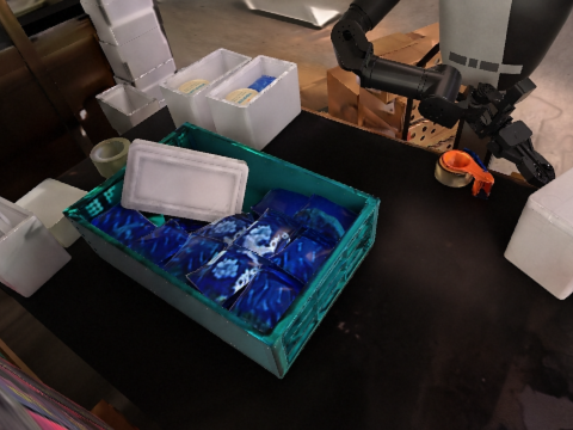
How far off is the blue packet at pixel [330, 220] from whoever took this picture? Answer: About 904 mm.
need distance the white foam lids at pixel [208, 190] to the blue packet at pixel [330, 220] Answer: About 319 mm.
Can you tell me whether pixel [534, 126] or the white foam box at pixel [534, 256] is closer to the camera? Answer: The white foam box at pixel [534, 256].
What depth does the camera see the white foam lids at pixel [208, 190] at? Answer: About 1007 mm.
